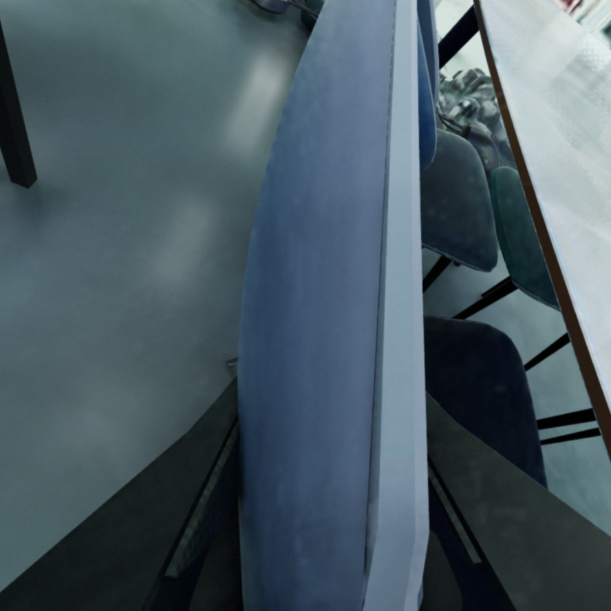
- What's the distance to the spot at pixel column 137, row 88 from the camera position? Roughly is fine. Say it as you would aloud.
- forty-six inches
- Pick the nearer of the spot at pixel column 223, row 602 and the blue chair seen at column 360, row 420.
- the blue chair seen at column 360, row 420
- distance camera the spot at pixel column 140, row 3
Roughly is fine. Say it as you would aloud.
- fifty-three inches
